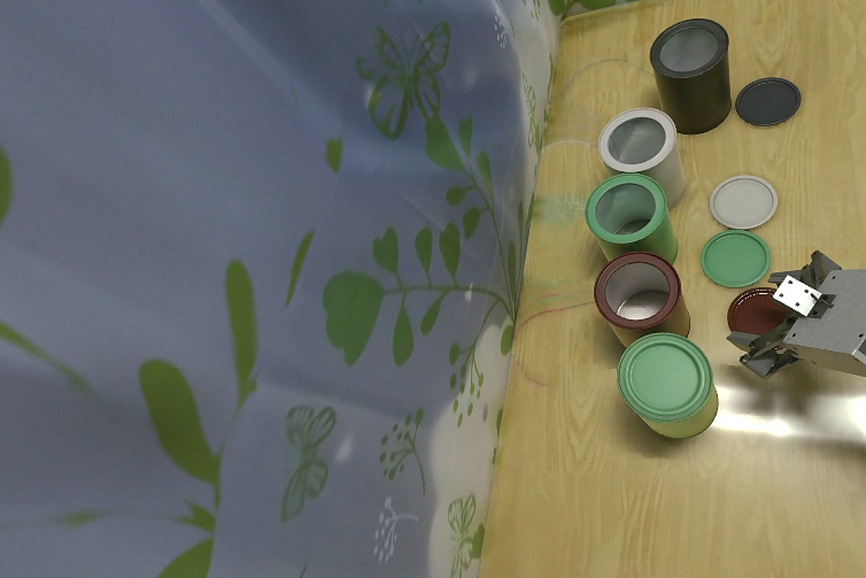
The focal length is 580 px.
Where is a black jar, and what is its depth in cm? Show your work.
Pixel: (703, 49)
Endpoints: (688, 19), (692, 134)
Size in the image = √((692 − 688)² + (134 − 19)²) = 115 px
Physical size ≈ 16.8 cm
Depth = focal length × physical size / size in the image = 580 × 16.8 / 115 = 84.7 cm
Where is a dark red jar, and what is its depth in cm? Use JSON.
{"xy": [643, 303], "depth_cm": 83.4}
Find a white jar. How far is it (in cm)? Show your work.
Pixel: (631, 131)
Endpoints: (605, 126), (683, 172)
Size in the image = √((683 − 605)² + (172 − 126)²) = 91 px
Physical size ≈ 13.1 cm
Depth = focal length × physical size / size in the image = 580 × 13.1 / 91 = 83.5 cm
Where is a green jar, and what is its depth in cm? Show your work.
Pixel: (700, 416)
Endpoints: (639, 415), (703, 351)
Size in the image = √((703 − 639)² + (415 − 351)²) = 91 px
Physical size ≈ 10.2 cm
Depth = focal length × physical size / size in the image = 580 × 10.2 / 91 = 65.0 cm
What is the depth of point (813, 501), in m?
0.665
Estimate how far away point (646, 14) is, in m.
1.032
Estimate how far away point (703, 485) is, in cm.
71.9
